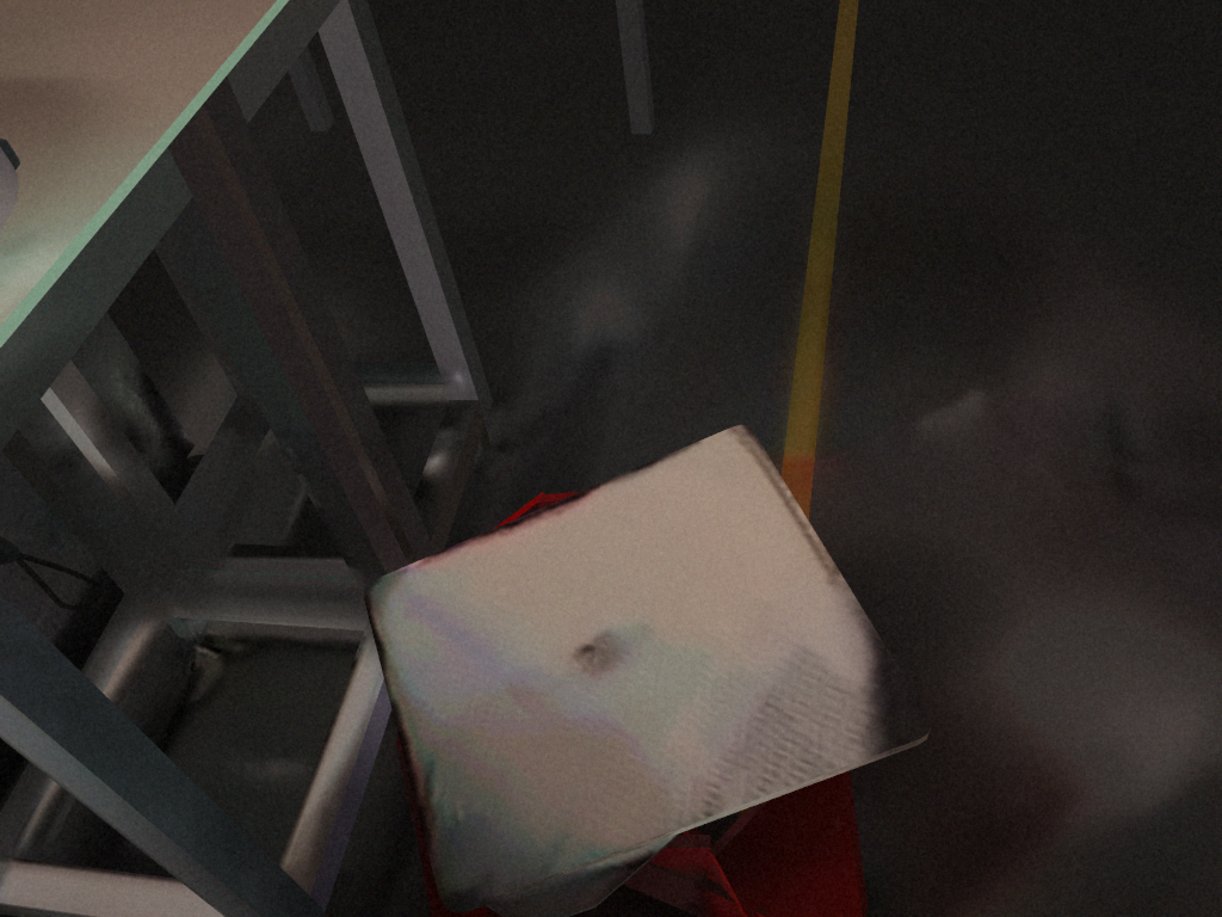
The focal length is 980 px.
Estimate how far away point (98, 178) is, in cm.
62.7
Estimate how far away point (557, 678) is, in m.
0.688
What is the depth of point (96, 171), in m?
0.634
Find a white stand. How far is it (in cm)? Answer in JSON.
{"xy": [181, 82], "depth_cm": 70.8}
